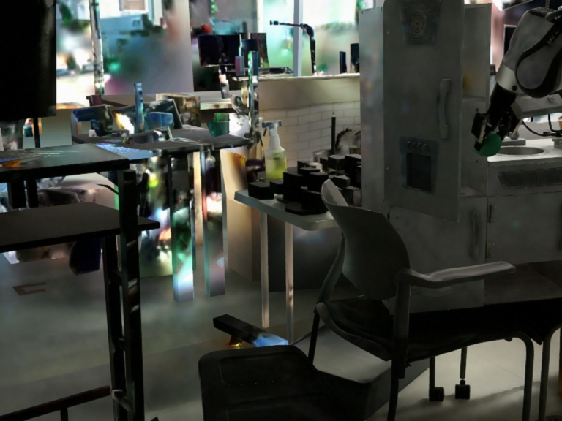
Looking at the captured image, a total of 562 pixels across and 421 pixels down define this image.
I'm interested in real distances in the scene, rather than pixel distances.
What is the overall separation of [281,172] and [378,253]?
1115mm

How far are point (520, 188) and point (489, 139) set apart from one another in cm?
20.0

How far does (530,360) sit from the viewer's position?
6.014ft

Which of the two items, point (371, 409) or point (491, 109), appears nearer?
point (491, 109)

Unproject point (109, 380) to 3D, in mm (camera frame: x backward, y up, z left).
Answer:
(-2547, -608, 612)

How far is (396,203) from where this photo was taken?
1695 mm

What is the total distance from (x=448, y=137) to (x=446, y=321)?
1.966ft

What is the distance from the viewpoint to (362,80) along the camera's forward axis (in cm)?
191.8

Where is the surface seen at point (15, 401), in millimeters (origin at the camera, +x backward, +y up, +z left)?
(-2411, -644, 894)

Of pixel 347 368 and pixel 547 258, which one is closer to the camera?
pixel 547 258

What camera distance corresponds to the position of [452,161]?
150.9cm

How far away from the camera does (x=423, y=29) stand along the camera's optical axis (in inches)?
59.72

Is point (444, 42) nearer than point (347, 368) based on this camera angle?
Yes

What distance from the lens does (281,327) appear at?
299.2 cm

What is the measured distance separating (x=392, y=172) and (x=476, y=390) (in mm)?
1093

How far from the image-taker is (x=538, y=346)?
2.748 metres

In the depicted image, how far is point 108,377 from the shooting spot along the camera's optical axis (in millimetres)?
2570
